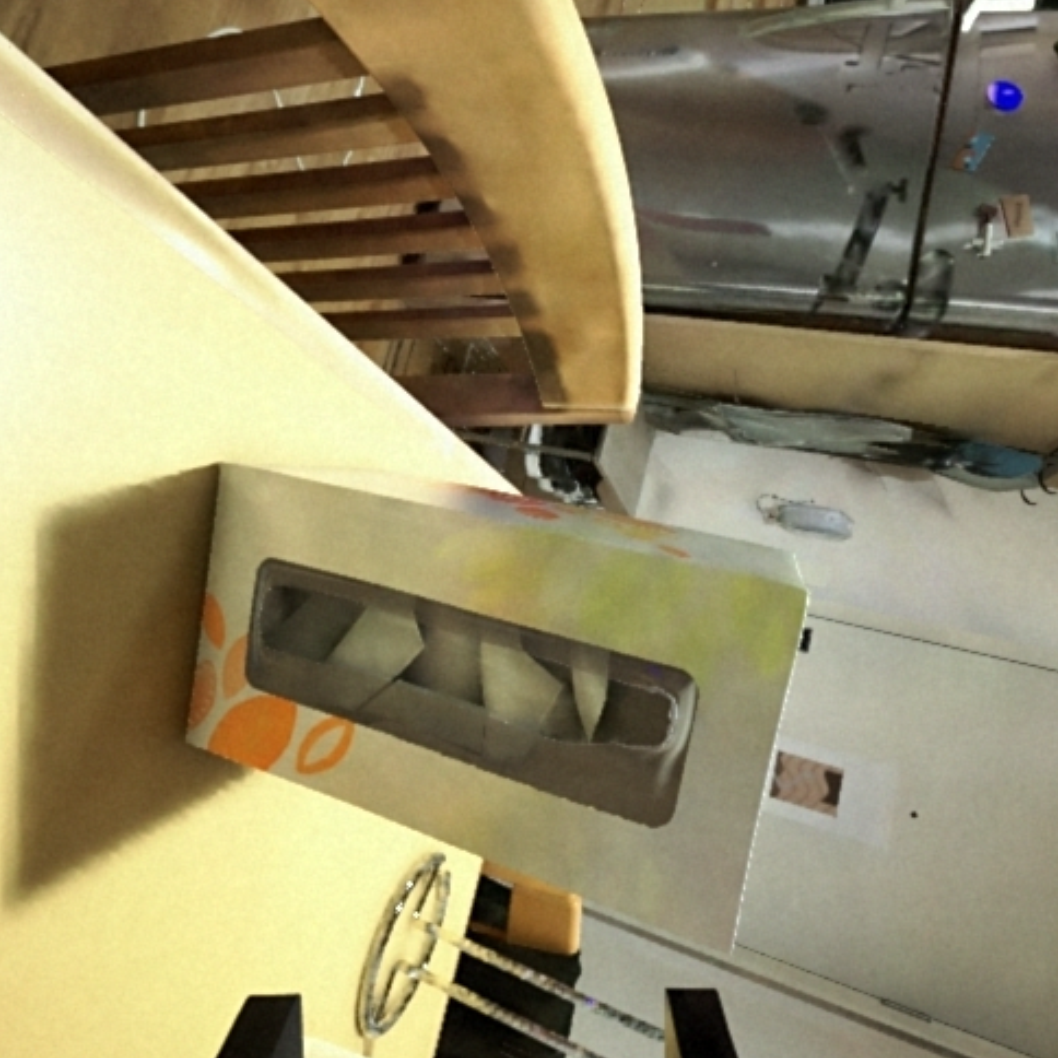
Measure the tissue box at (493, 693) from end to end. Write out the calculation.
Actual span ≈ 22.2 cm
Edges: (201, 630), (773, 755)
Span in the image = √((773 - 201)² + (755 - 630)²) = 585 px
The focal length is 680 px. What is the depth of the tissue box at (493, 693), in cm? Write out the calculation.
Depth = focal length · actual span / span in the image = 680 · 22.2 / 585 = 25.8 cm
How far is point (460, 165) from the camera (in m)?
0.339
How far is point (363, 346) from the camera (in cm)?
168.0
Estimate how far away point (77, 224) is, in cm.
20.6
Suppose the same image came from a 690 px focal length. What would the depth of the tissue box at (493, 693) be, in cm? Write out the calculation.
Depth = focal length · actual span / span in the image = 690 · 22.2 / 585 = 26.2 cm
